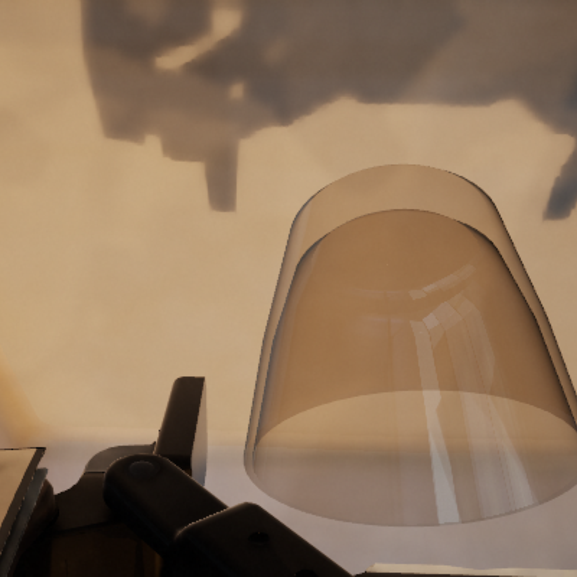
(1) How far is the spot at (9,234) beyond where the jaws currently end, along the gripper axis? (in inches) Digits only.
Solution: 2.1
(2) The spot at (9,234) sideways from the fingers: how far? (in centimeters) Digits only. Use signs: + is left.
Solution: +10.6
